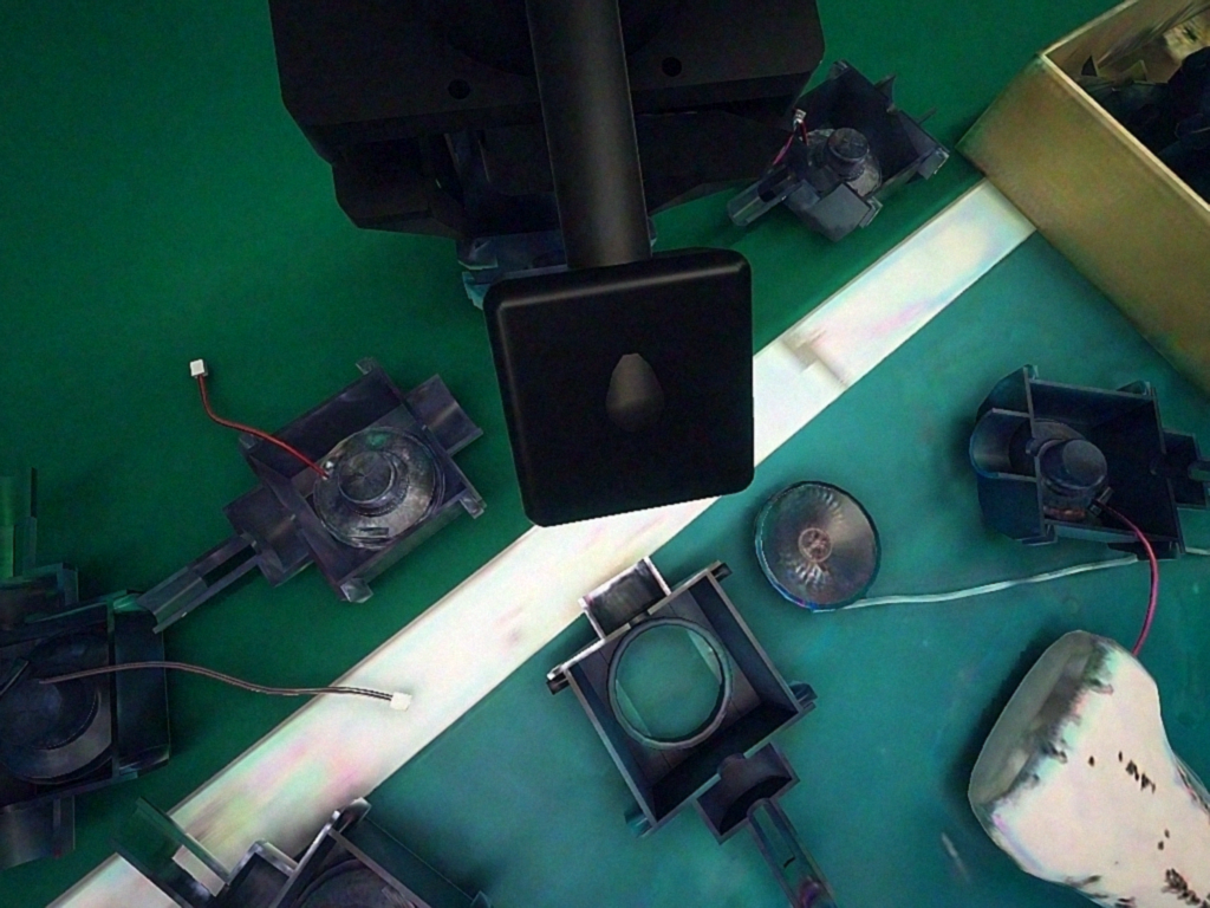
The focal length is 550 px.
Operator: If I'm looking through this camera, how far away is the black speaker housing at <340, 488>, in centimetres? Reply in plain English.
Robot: 19.5 cm from the camera.
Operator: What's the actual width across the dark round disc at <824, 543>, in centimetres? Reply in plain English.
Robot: About 4.9 cm.
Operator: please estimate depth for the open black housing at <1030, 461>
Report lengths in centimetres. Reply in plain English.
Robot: Estimated at 21.1 cm.
